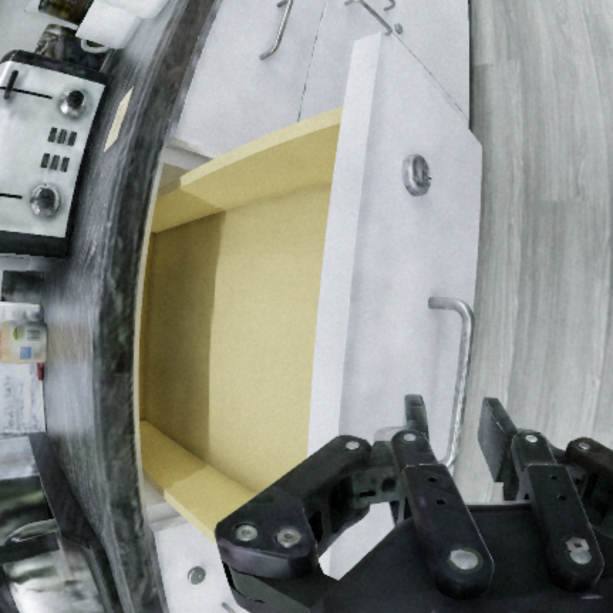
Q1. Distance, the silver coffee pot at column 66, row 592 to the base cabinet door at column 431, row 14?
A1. About 125.6 centimeters, straight-line.

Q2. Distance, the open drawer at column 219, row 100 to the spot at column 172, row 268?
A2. About 25.1 centimeters, straight-line.

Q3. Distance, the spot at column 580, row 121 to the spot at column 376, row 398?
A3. About 102.2 centimeters, straight-line.

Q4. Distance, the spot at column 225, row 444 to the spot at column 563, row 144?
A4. About 102.0 centimeters, straight-line.

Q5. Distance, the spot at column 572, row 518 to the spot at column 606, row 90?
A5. About 114.8 centimeters, straight-line.

